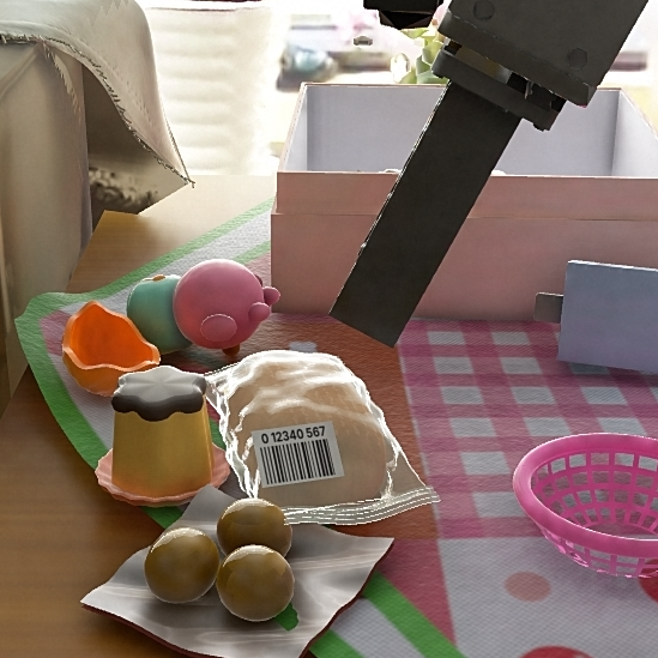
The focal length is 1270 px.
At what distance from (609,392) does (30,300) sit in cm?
25.3

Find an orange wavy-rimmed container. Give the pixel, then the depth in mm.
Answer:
[112,351], 532 mm

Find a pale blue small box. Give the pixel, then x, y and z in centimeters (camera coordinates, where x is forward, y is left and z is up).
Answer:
(638, 309), at (52.6, -12.8, 0.8)

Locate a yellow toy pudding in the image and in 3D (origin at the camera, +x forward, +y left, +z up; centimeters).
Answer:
(150, 474), at (42.9, 6.0, -4.9)

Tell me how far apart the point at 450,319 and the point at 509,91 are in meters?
0.24

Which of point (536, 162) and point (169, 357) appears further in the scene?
point (536, 162)

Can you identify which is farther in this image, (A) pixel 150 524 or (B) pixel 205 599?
(A) pixel 150 524

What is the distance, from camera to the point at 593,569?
390 millimetres

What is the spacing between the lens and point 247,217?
2.374 feet

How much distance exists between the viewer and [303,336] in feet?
1.87

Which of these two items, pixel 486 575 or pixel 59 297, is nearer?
pixel 486 575

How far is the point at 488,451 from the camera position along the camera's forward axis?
1.544 feet

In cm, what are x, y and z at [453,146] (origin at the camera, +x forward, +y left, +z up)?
(38.0, -3.7, 5.4)

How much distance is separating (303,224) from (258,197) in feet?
0.71

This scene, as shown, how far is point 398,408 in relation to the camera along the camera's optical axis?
0.51 metres

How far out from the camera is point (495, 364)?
1.790 feet

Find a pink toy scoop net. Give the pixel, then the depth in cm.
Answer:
(604, 545), 37.0 cm

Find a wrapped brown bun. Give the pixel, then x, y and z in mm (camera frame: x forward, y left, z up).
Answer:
(317, 412), at (420, 4, -28)

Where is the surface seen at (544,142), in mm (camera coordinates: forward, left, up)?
(744, -126, 109)

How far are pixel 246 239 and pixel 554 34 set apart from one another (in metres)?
0.38

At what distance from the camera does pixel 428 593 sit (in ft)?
1.27

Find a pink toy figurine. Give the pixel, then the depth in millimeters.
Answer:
(229,302), 520 millimeters

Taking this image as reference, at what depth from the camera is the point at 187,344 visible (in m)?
0.54
